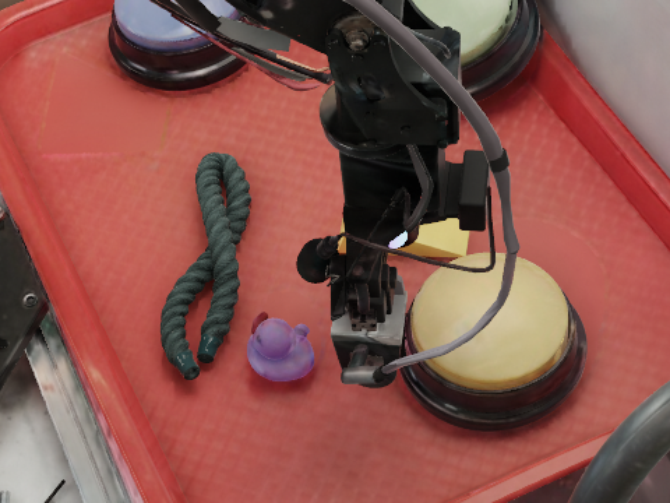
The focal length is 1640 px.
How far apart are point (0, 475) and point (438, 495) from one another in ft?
0.70

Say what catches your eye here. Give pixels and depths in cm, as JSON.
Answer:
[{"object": "purple rubber duck", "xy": [285, 344], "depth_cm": 75.9}, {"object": "dark green rope", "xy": [215, 327], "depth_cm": 79.0}]

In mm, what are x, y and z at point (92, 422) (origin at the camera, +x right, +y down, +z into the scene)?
(-115, 81, 778)

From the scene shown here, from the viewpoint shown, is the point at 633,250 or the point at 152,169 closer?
the point at 633,250

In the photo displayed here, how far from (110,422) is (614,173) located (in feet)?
0.93

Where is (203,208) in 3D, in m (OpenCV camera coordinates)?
(-0.067, -0.022, 0.830)

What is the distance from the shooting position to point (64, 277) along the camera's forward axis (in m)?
0.81

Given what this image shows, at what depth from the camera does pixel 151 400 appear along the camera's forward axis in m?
0.78

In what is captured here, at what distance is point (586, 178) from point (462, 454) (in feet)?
0.58

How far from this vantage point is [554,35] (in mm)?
887

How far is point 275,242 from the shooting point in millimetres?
835

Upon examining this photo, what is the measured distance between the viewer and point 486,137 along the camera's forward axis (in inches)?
22.26

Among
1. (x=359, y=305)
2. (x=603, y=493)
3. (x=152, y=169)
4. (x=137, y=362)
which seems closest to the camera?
(x=603, y=493)

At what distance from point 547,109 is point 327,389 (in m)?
0.21

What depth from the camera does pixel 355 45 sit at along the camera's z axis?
23.09 inches

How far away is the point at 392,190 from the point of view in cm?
66.3

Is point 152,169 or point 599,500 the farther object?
point 152,169

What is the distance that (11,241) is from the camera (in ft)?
2.70
